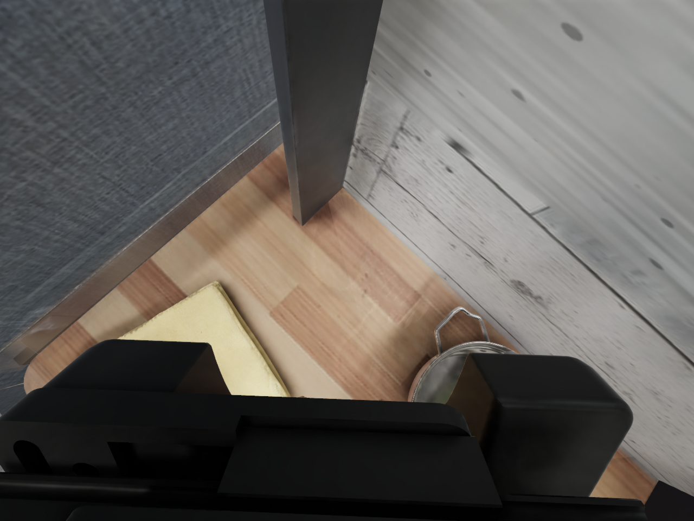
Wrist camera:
**Question:** What's the z-distance of point x=394, y=281 from the camera?
**Answer:** 23.1cm

**Question:** Depth to point x=122, y=289, please.
**Answer:** 21.1cm

**Question:** So how far away from us is point x=32, y=371 in this picture?
**Answer:** 19.7cm

**Question:** Am I right that point x=463, y=336 is closer to the camera than point x=366, y=414, or not? Return a boolean.
**Answer:** False

**Question:** Is point x=205, y=467 less than 6cm away from where the picture was taken? Return a boolean.
**Answer:** True

**Question:** What's the straight distance from point x=164, y=278 over to point x=122, y=289?
**Answer:** 2.8cm

**Question:** What's the camera's distance to point x=164, y=278?
**Answer:** 21.5cm

